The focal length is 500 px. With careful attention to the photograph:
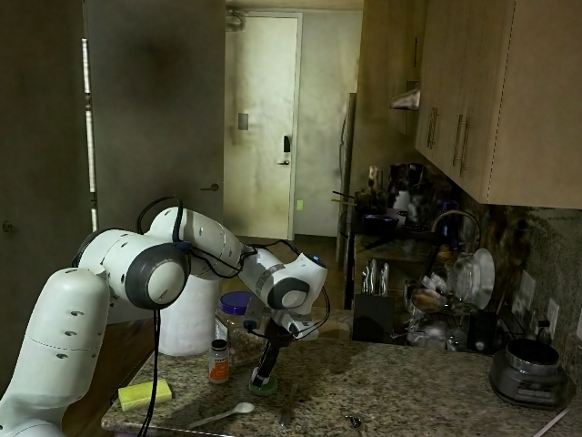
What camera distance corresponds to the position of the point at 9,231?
2.510m

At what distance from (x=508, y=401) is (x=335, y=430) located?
46.9cm

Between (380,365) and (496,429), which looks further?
(380,365)

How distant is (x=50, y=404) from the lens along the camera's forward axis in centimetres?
72.7

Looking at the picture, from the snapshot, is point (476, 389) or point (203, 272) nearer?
point (203, 272)

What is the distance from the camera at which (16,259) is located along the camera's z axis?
2583 mm

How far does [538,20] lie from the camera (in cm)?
123.4

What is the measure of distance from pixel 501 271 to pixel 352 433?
48.61 inches

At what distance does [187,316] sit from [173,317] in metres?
0.041

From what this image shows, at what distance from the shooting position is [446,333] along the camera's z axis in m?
1.678

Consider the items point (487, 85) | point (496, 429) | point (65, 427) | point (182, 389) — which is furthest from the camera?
point (65, 427)

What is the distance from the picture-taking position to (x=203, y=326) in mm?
1414

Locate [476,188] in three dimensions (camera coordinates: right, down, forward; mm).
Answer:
(521, -85, 1396)

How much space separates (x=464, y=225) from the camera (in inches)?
110.11

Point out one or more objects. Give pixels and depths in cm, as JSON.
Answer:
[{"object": "pill bottle", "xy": [215, 359], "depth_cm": 126.8}, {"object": "small keys", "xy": [350, 414], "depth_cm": 117.5}, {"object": "spoon", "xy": [245, 405], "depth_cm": 118.5}]

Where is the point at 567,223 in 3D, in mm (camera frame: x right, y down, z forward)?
(829, 15, 1491)

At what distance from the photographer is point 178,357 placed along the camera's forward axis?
140.5 cm

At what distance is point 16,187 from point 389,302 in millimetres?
1993
